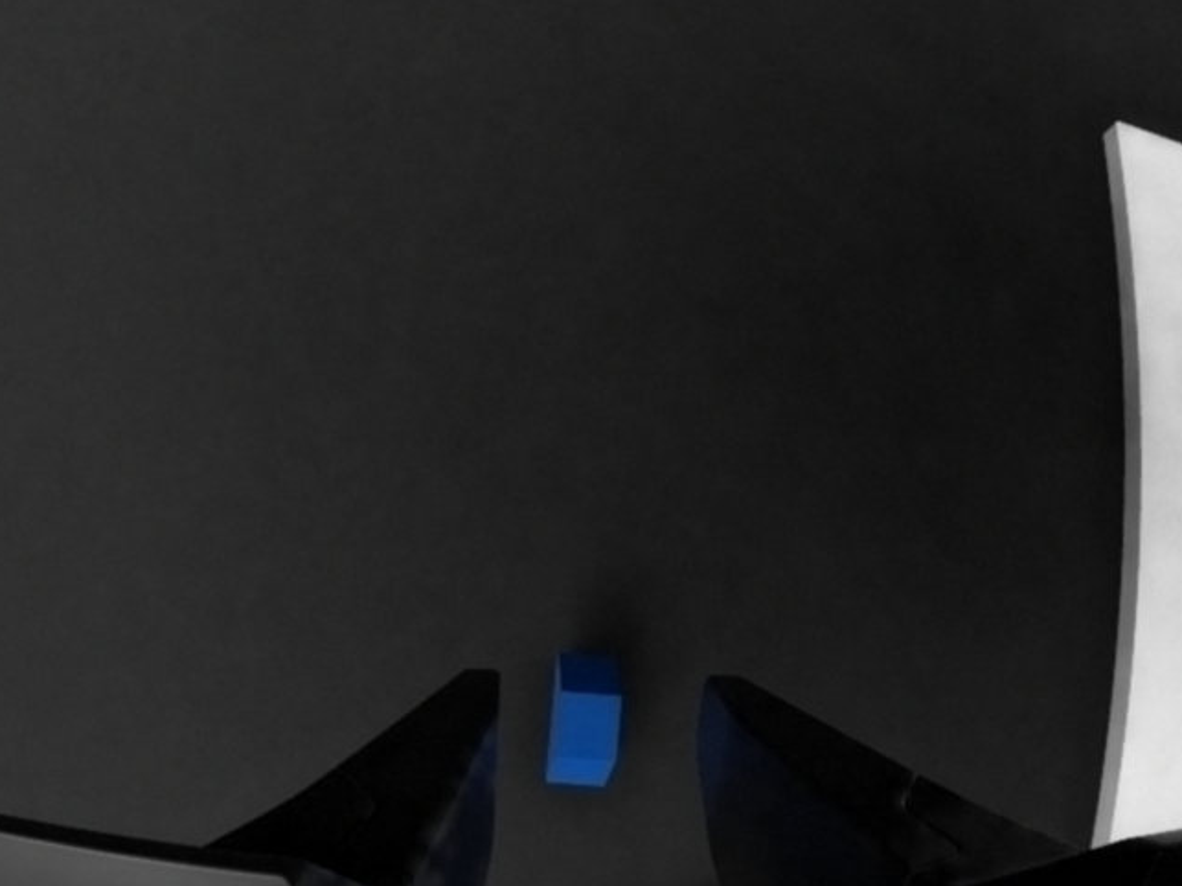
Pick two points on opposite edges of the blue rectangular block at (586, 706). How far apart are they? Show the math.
Real size ≈ 2.1 cm
Edge pixels: (579, 784), (591, 656)
Apparent size = √((591 − 579)² + (784 − 656)²) = 129 px
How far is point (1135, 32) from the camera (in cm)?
19.2
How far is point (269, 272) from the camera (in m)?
0.176
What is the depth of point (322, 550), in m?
0.164
